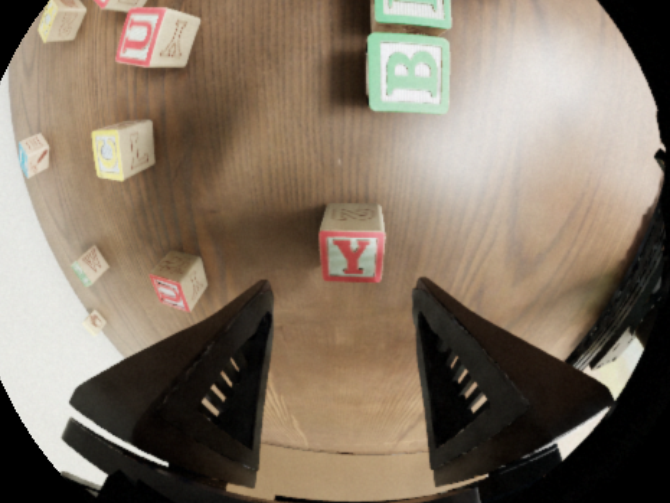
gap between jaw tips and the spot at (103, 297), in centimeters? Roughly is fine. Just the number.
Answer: 35
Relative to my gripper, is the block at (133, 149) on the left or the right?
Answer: left
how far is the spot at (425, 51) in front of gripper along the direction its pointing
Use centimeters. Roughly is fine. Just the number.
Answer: 2
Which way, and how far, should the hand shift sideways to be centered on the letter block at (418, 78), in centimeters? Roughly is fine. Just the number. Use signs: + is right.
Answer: 3
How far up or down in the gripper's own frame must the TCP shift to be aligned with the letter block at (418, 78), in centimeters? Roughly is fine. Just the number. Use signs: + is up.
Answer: 8
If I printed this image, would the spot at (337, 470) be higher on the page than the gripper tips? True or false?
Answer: false
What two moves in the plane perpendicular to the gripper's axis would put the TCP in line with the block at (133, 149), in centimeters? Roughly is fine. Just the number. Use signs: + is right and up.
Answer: -12, 6
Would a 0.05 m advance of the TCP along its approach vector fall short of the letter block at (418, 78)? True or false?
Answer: false
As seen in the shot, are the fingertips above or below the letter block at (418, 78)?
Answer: below
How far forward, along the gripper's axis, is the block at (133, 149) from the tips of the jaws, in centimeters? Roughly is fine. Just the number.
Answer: 4
